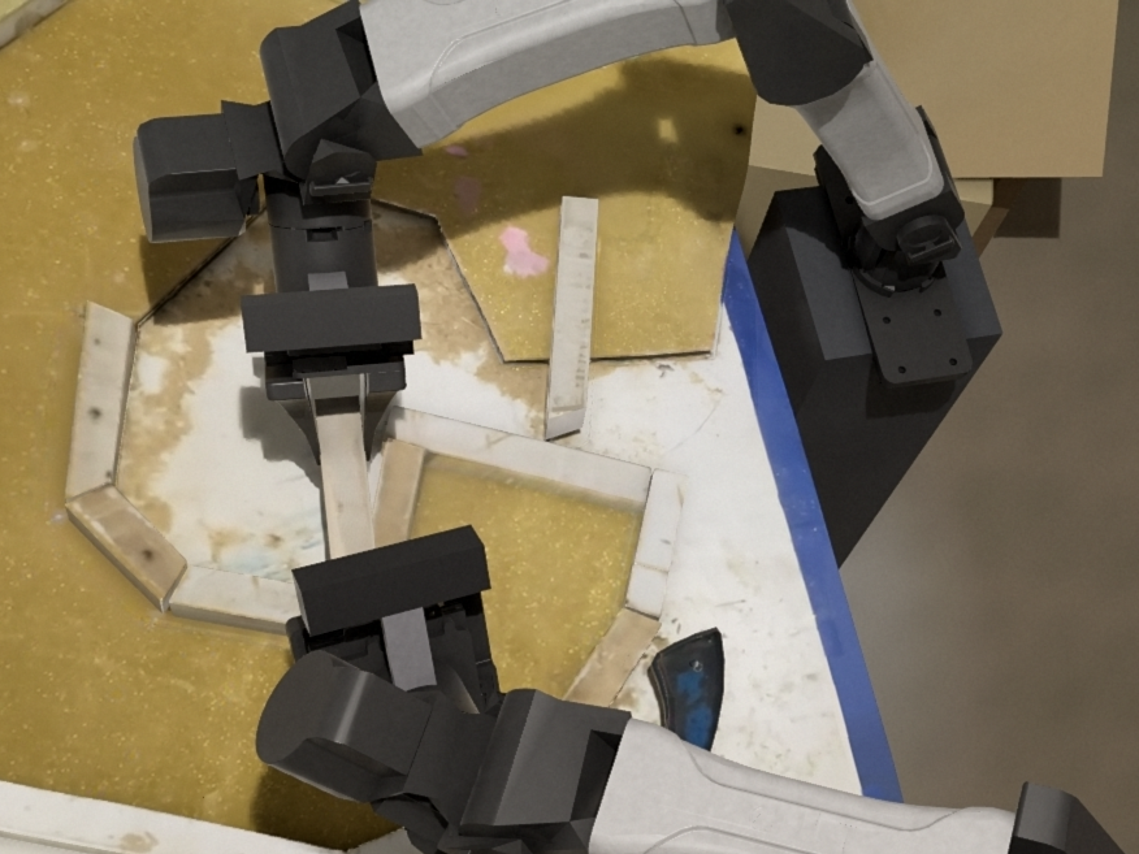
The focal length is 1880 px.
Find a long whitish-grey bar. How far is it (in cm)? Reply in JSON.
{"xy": [571, 417], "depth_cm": 123.4}
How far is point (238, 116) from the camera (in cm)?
100.2
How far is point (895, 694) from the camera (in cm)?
196.6
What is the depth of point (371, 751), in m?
0.840
